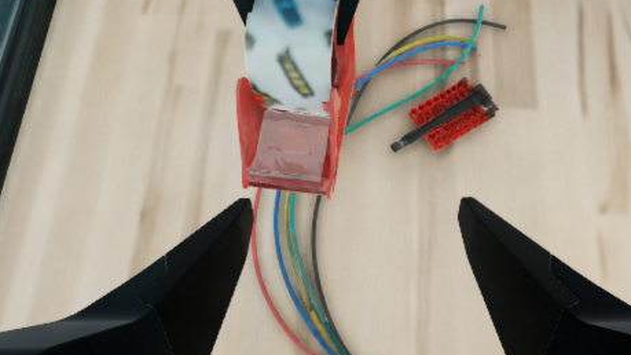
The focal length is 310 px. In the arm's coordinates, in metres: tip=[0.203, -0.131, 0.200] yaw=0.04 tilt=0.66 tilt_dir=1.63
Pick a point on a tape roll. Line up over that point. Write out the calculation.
Tape roll: at (292, 32)
Going straight down, the gripper lands at: (355, 206)
Offset right in the picture ≈ -0.035 m
Offset up in the picture ≈ 0.096 m
Picture right, in the arm's axes = (cos(yaw), sin(yaw)) = (cos(0.04), sin(0.04)) = (0.999, 0.040)
Picture up, in the arm's axes = (-sin(yaw), cos(yaw)) = (-0.040, 0.999)
Move = offset right · picture right + offset up · picture up = -0.035 · (0.999, 0.040) + 0.096 · (-0.040, 0.999) = (-0.039, 0.095) m
Goal = tip + move = (0.203, -0.131) + (-0.039, 0.095) = (0.164, -0.036) m
Distance to move = √((-0.039)² + 0.095²) = 0.103 m
Lined up already (within 0.02 m)? 0.103 ≥ 0.02, so no
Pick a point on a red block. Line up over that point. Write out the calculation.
Red block: at (446, 130)
Going straight down, the gripper lands at: (355, 206)
Offset right in the picture ≈ 0.088 m
Offset up in the picture ≈ 0.074 m
Picture right, in the arm's axes = (cos(yaw), sin(yaw)) = (cos(0.04), sin(0.04)) = (0.999, 0.040)
Picture up, in the arm's axes = (-sin(yaw), cos(yaw)) = (-0.040, 0.999)
Move = offset right · picture right + offset up · picture up = 0.088 · (0.999, 0.040) + 0.074 · (-0.040, 0.999) = (0.085, 0.077) m
Goal = tip + move = (0.203, -0.131) + (0.085, 0.077) = (0.288, -0.054) m
Distance to move = √(0.085² + 0.077²) = 0.115 m
Lined up already (within 0.02 m)? 0.115 ≥ 0.02, so no
